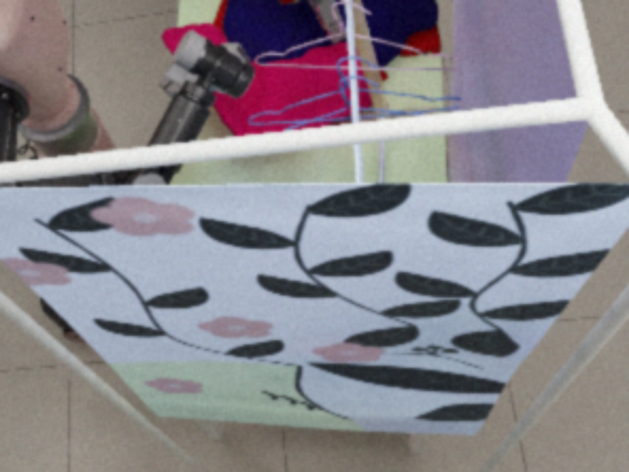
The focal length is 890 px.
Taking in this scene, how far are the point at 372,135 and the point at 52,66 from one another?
0.882m

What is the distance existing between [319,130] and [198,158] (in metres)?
0.116

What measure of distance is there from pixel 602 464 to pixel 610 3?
1.394 meters

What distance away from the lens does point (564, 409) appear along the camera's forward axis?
8.068 feet

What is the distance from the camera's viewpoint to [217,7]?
210.0 cm

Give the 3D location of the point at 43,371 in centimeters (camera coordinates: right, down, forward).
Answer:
(-79.0, 39.7, 255.1)

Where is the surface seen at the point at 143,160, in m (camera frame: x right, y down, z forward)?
(-0.162, -0.071, 0.835)

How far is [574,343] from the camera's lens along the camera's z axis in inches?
99.26

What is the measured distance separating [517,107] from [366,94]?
111.5 centimetres

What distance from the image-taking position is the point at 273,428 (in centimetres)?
246.7

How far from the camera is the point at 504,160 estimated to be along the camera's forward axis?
4.031 feet

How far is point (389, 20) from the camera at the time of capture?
2.024 meters

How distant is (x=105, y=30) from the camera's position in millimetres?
2988

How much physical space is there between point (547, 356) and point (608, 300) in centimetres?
22.8

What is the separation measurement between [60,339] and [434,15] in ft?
4.598

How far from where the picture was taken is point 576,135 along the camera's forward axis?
892 mm

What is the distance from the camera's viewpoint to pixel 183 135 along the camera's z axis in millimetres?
1381

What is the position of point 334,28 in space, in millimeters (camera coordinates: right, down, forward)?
(40, -434, 1884)
